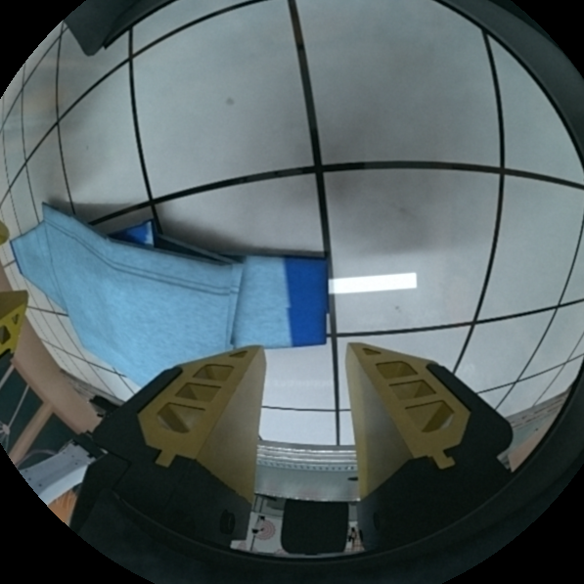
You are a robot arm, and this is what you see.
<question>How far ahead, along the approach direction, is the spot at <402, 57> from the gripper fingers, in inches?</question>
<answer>about 1.5 inches</answer>
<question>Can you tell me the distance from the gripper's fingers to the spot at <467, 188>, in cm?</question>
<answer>about 11.2 centimetres</answer>
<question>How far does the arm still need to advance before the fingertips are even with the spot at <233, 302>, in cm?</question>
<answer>about 4.2 centimetres</answer>
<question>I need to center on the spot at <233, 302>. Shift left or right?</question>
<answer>left</answer>
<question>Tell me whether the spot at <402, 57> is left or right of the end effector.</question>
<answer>right</answer>
